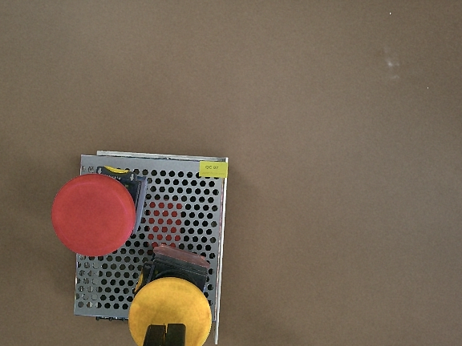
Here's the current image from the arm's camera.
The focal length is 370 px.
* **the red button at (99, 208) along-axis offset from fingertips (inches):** 0.6
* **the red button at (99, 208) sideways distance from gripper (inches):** left: 1.3
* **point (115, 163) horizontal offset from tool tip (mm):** left: 41
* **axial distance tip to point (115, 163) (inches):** 3.7
